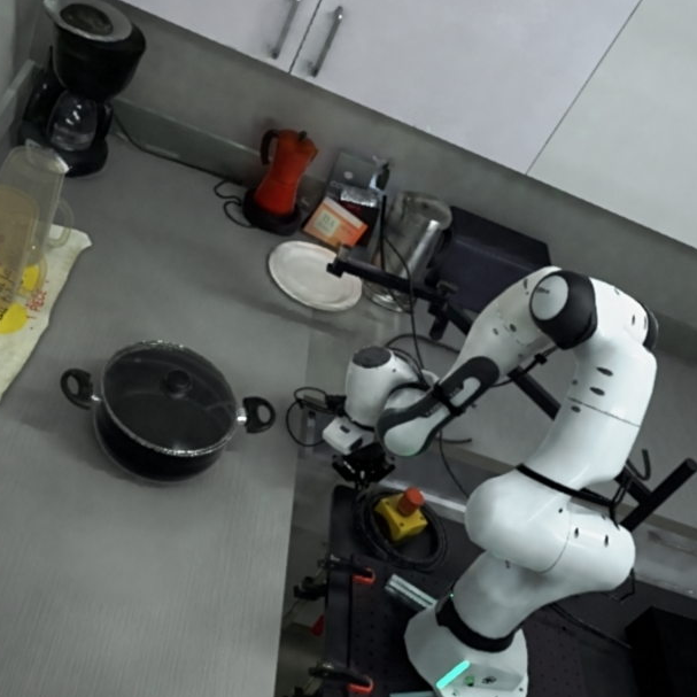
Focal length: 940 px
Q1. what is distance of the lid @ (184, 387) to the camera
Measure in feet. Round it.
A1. 5 ft.

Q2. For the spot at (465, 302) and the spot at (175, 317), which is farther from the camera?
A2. The spot at (465, 302).

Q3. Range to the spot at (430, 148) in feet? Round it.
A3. 8 ft.

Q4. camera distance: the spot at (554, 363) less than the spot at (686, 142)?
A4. No.

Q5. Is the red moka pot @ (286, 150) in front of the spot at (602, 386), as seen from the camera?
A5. No.

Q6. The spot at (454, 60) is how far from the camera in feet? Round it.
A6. 6 ft.

